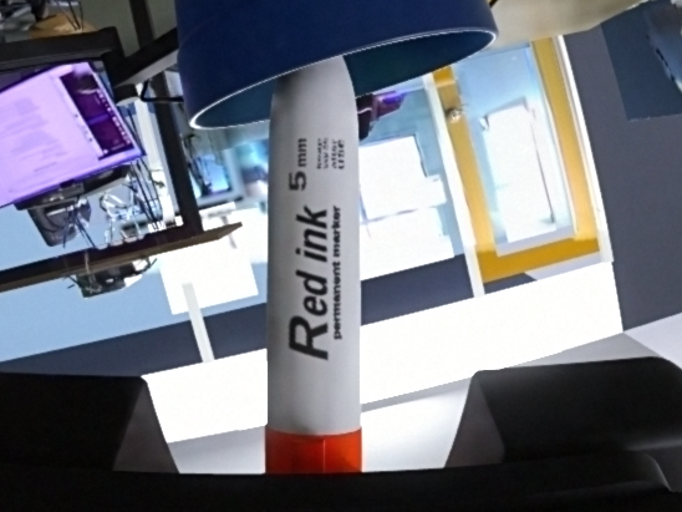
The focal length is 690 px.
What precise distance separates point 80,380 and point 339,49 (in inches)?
3.33

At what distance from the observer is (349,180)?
14.9 cm

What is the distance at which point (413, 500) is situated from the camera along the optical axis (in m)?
0.04

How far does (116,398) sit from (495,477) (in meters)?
0.03

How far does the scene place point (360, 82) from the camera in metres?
0.19

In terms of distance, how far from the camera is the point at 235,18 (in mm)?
124

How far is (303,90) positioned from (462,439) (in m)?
0.10

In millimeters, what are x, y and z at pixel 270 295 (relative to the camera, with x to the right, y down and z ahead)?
(-16, 9, 153)

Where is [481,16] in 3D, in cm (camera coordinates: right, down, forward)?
(2.9, -4.9, 13.3)

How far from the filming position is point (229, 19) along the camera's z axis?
12.4cm

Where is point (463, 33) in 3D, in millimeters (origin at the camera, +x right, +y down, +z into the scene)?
(32, -57, 167)

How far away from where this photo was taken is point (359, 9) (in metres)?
0.12

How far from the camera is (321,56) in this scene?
0.392 ft

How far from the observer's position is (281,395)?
0.15m

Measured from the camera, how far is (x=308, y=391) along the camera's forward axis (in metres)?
0.15
